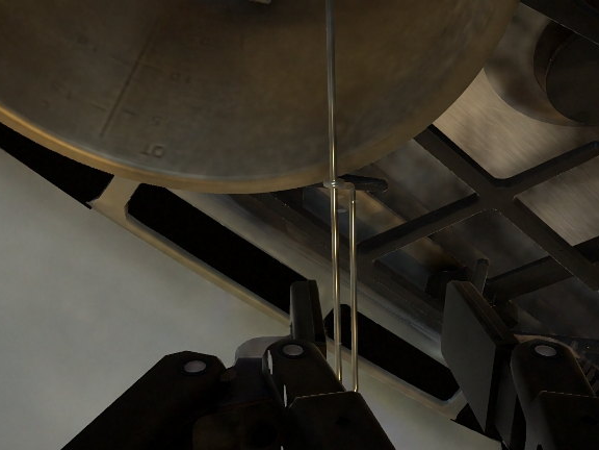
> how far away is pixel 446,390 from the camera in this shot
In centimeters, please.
Somewhere near 47.6 cm.
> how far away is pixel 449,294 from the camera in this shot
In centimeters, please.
Somewhere near 16.5 cm.
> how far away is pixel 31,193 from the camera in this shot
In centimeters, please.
Somewhere near 37.5 cm.
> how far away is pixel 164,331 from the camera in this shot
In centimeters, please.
Somewhere near 39.9 cm.
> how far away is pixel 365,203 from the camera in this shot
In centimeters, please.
Somewhere near 42.2 cm.
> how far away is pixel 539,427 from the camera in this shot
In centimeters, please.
Somewhere near 9.9 cm.
